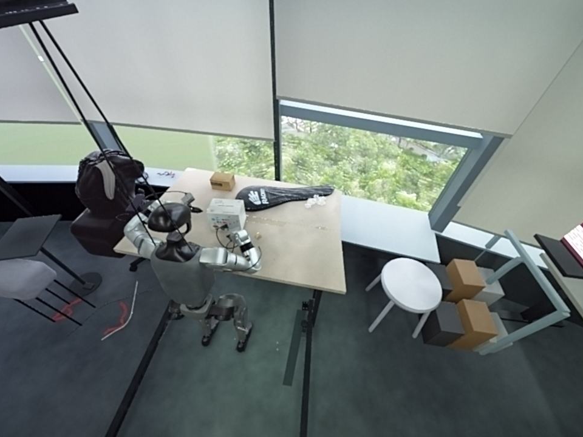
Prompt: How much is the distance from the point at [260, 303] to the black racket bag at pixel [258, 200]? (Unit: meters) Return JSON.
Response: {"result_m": 0.89}

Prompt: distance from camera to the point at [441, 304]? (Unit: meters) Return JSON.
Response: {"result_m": 1.61}

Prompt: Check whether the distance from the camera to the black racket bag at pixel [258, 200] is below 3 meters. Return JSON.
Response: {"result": true}

